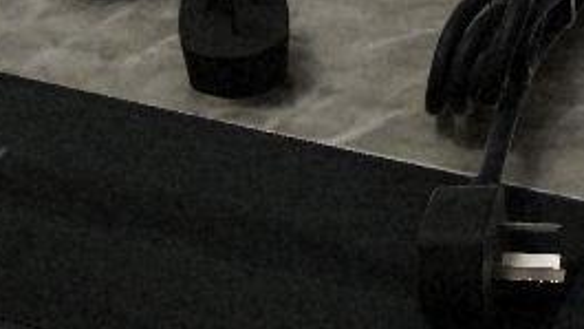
[request] How much distance separates the camera from pixel column 574, row 20?
[a] 43.7 centimetres
[b] 63.7 centimetres
[c] 92.8 centimetres
[reply] c
[request] How far is the black cord at pixel column 512, row 107 from me, looking through this camera?
[a] 14.1 centimetres
[b] 87.7 centimetres
[c] 47.7 centimetres
[d] 26.0 centimetres
[reply] b
[request] i need the depth for pixel column 109, row 87
[a] 173.3 centimetres
[b] 93.0 centimetres
[c] 49.9 centimetres
[d] 322.7 centimetres
[reply] b
[request] Could you tell me how far apart pixel column 408, row 93 and the black cord at pixel column 512, row 107 really are?
[a] 5.0 centimetres
[b] 8.0 centimetres
[reply] a
[request] From pixel column 459, row 252, how far is pixel column 574, row 20?
[a] 15.7 centimetres
[b] 5.1 centimetres
[c] 8.9 centimetres
[d] 27.6 centimetres
[reply] a
[request] Distance of pixel column 109, row 87 relative to pixel column 212, row 177?
[a] 14.3 centimetres
[b] 6.8 centimetres
[c] 30.2 centimetres
[d] 63.8 centimetres
[reply] b
